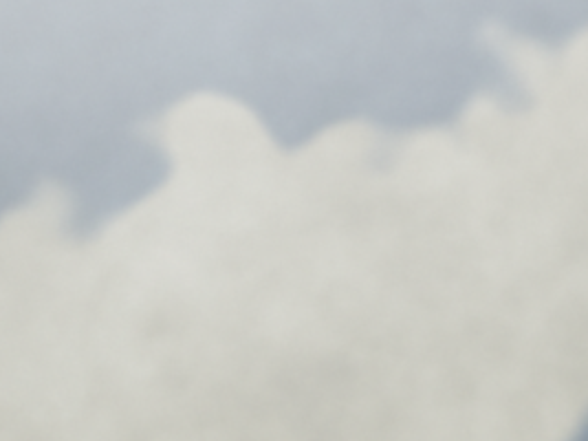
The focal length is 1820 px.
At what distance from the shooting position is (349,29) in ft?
0.974

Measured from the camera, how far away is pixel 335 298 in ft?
0.940

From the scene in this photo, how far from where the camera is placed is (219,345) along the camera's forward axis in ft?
0.939

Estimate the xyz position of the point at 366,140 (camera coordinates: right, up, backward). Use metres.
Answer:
(0.012, 0.013, -0.292)

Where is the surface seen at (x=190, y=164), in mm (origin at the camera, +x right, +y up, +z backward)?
(-16, 9, -294)

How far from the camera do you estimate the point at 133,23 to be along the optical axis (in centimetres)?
30.0

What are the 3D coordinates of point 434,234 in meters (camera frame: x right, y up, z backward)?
(0.022, -0.002, -0.288)

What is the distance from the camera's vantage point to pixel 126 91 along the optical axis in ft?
0.976

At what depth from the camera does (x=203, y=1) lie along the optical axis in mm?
300

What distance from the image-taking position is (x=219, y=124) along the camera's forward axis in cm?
29.5

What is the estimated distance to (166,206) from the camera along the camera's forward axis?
0.292 m

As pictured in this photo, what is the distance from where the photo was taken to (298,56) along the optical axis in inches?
11.67
